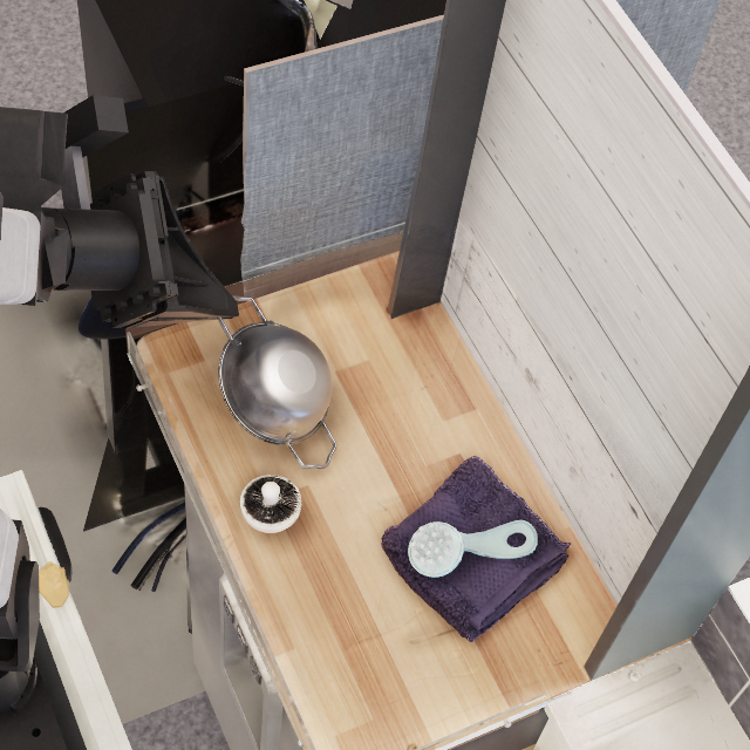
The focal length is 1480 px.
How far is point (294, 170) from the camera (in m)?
1.136
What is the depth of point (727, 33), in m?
2.290
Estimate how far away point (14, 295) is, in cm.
86.6
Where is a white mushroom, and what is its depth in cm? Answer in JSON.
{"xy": [263, 513], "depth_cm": 108.4}
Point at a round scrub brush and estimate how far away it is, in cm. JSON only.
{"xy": [429, 549], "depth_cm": 108.3}
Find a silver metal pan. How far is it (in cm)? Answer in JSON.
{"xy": [283, 372], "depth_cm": 110.1}
